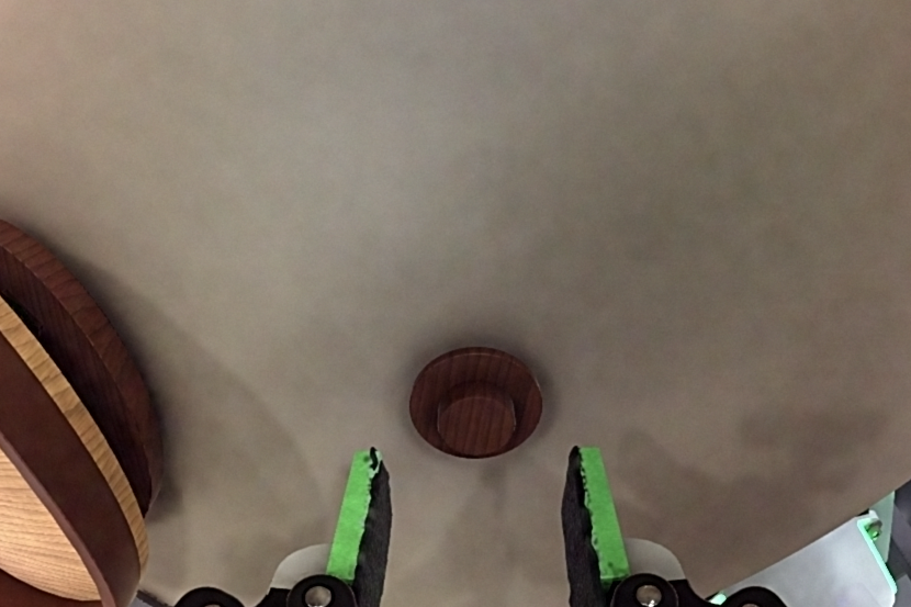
> Give the lateral move that would center the gripper on the point at <721, 255>. No need to be exact.
0.07m to the right.
> Compute the distance along the gripper's forward axis from the finger tips to the plug. No need to be exact.
About 0.02m.
> Give me the side offset to the point at <874, 602>, measured from the fingertips. No need to be exact.
0.31m to the right.
> remaining TCP advance to the point at <26, 117>? No need to be exact.
About 0.04m.
